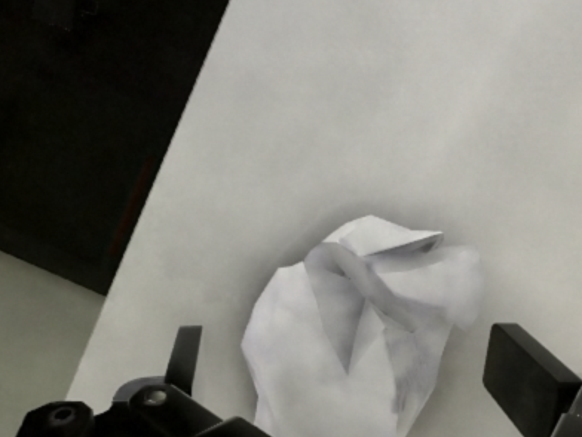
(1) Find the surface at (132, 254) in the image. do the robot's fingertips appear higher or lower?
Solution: lower
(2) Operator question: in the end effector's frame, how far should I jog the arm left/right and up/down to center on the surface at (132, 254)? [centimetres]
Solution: left 7.0 cm; up 2.1 cm
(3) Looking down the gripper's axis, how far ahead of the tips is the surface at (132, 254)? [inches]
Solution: around 0.8 in
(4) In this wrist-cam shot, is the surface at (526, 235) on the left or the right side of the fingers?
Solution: right
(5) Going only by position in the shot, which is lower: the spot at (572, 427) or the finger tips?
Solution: the spot at (572, 427)
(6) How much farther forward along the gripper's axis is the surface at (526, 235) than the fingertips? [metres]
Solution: around 0.020 m
